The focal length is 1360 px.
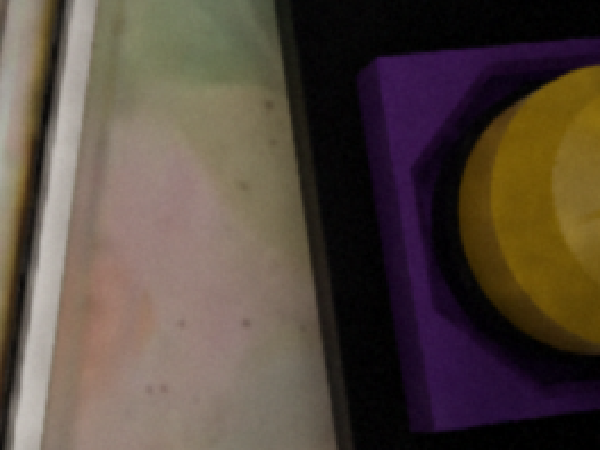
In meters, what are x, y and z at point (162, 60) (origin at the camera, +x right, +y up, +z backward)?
(-0.026, 0.032, -0.260)

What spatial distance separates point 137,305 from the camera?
25.3 cm

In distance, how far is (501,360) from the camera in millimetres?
240

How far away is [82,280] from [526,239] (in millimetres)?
82

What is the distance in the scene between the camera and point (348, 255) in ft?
0.82

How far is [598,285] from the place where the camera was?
0.22 meters

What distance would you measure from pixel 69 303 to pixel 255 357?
0.119ft

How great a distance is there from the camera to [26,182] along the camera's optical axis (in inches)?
10.07

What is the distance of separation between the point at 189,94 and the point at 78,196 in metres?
0.03

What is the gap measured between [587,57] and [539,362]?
0.06 m

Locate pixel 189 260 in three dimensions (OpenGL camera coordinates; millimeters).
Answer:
(-21, -7, -256)

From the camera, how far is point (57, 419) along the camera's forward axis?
0.809 ft

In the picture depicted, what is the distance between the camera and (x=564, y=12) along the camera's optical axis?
26.7 cm

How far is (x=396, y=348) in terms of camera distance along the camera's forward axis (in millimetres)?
250

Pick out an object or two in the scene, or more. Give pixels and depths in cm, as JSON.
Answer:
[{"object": "bell", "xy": [537, 185], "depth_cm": 21.9}]
